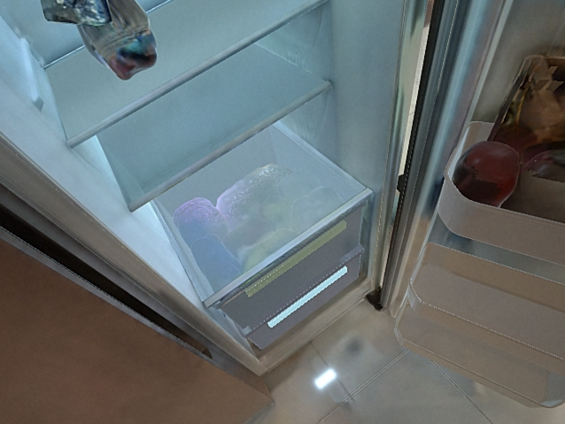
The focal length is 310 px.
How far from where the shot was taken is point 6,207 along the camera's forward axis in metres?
0.231

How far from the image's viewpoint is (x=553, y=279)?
66.4cm

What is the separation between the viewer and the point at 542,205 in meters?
0.416

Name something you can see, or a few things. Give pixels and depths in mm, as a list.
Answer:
- crisper drawer (290, 280): 799 mm
- glass fridge shelf (188, 20): 562 mm

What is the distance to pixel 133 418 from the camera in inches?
19.96

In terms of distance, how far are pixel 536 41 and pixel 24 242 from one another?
545mm

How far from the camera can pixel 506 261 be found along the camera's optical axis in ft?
2.251

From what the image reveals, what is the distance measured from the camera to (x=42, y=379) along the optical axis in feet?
1.042

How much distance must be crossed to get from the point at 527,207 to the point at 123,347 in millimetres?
531

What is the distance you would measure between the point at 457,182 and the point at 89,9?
495 mm

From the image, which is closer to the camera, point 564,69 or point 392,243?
point 564,69

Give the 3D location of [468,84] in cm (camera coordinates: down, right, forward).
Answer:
(-14.1, 20.0, 37.8)

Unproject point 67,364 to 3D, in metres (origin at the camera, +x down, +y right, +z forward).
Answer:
(0.172, -0.246, 0.326)

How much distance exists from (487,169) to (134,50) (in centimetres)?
49.2

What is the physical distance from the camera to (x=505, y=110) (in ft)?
1.304

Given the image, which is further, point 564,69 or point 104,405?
point 104,405

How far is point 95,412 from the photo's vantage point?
423mm

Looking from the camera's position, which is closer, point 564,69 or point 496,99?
point 564,69
